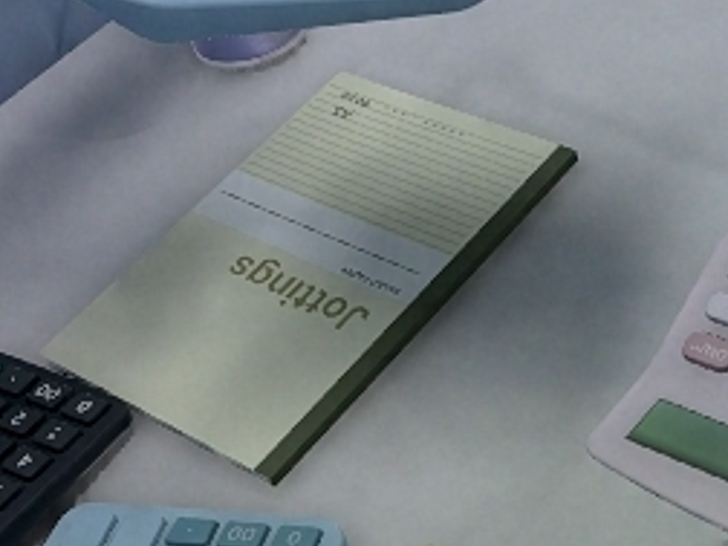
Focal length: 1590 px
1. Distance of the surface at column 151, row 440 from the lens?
Approximately 66.8 centimeters.
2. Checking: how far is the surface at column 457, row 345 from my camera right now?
Approximately 66.1 centimeters.
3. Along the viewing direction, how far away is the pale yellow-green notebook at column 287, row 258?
71.7 centimeters, roughly.
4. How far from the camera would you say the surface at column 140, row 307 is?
Around 71.8 centimeters.
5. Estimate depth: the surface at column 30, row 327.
Roughly 74.0 centimeters.
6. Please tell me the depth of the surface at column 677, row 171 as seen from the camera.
Estimated at 70.1 centimeters.
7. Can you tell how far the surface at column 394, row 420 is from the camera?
64.0 centimeters or so.
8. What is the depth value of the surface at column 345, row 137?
Depth: 76.7 centimeters.
